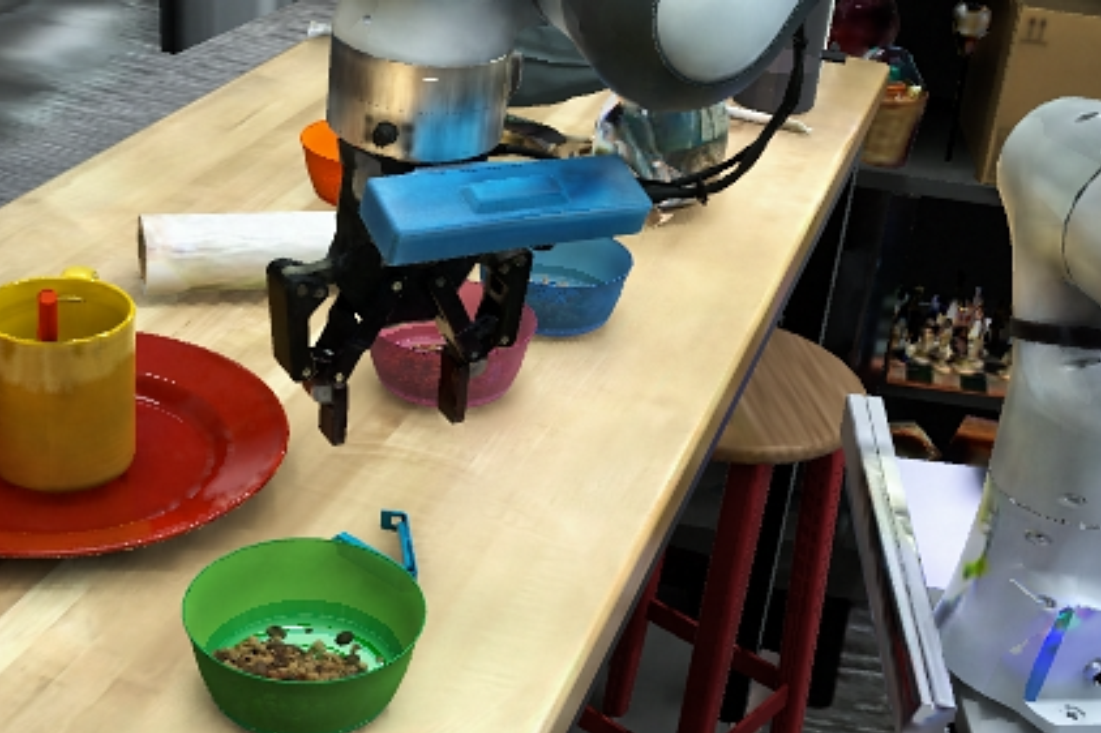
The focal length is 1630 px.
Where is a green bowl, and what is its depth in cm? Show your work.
Pixel: (215, 616)
Endpoints: (190, 639), (417, 639)
Apparent size = 417 − 190 = 227 px
Physical size ≈ 11.3 cm
Depth = focal length × physical size ÷ apparent size = 1630 × 11.3 ÷ 227 = 81.1 cm
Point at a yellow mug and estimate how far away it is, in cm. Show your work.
Pixel: (43, 387)
Endpoints: (54, 276), (54, 493)
Apparent size = 493 − 276 = 217 px
Physical size ≈ 12.9 cm
Depth = focal length × physical size ÷ apparent size = 1630 × 12.9 ÷ 217 = 96.9 cm
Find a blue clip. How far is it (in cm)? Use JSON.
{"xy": [400, 530], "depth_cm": 93.7}
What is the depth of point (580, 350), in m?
1.188
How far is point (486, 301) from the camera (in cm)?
89.6
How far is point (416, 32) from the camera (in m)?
0.745
